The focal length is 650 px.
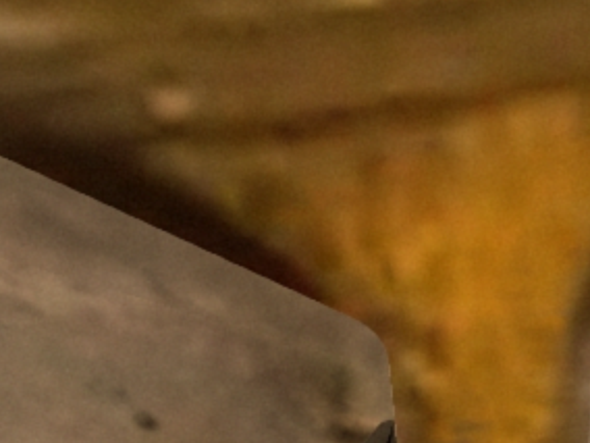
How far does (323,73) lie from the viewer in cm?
6.2

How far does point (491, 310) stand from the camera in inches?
2.74

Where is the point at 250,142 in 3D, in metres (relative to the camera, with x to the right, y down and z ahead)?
(-0.003, -0.007, 0.066)

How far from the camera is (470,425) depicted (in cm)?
7.7

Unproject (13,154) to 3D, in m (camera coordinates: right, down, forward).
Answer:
(-0.025, -0.006, 0.071)

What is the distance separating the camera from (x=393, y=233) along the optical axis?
0.068m

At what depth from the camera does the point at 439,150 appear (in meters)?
0.063

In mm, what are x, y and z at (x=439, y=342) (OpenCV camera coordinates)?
(17, 14, 73)

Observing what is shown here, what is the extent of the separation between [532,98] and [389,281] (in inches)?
0.96

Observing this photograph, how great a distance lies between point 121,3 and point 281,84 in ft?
0.046

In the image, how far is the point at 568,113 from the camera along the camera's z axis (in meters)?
0.059

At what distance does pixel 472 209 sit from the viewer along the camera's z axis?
0.213 ft

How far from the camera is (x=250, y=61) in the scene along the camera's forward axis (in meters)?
0.063

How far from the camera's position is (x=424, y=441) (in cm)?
8.0

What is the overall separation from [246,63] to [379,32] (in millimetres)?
12
